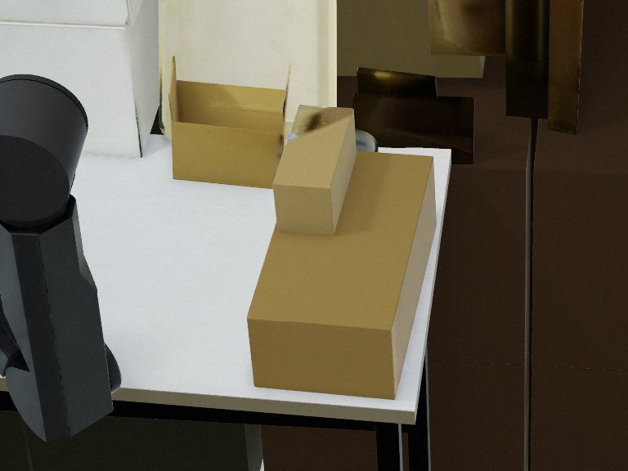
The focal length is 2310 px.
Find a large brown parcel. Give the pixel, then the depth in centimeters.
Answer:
(343, 307), 269.0 centimeters

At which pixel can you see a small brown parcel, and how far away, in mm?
(325, 143), 2811 mm

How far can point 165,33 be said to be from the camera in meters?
3.101

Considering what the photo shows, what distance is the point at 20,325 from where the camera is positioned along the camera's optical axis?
8.415 feet

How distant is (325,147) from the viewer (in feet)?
9.202

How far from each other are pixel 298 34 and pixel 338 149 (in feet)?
1.096

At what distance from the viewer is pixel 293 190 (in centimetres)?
275.8

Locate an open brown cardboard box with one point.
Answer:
(251,122)

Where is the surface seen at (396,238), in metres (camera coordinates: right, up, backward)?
(0.100, -0.003, -2.783)

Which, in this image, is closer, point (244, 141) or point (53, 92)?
point (53, 92)

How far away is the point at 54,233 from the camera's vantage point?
2.467 metres

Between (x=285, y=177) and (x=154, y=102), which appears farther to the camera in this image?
(x=154, y=102)

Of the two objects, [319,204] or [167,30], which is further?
[167,30]

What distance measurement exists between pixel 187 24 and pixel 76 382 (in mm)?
670

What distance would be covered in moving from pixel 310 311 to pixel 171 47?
577 millimetres

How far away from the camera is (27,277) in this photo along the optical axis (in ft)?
8.196

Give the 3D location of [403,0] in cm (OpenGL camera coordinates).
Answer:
(12.5, 32.8, -321.6)

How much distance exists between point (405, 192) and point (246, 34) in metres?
0.389

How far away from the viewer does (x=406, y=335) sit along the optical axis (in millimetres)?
2788

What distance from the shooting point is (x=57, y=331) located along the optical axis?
2.556 meters
